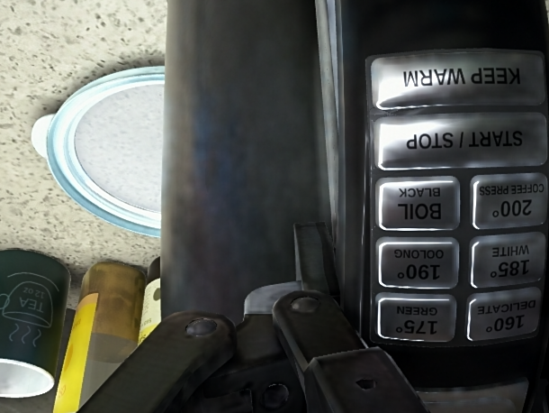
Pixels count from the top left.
Which is further off, the dark green cup at <23, 325> or the surface at <469, 319>?

the dark green cup at <23, 325>

The dark green cup at <23, 325> to the surface at <184, 247>, how far?

43.5 cm

distance camera the surface at <538, 411>

16.2 cm

how far away is the surface at <184, 247> from the camera in this shot

20.6 cm

how far away is the surface at <466, 168> from the camera in this shot

11.2 cm

Say which is nearer to the lens: the surface at <4, 53> or the surface at <391, 25>.

the surface at <391, 25>

What's the camera's distance to the surface at <473, 297>?

11.5 cm

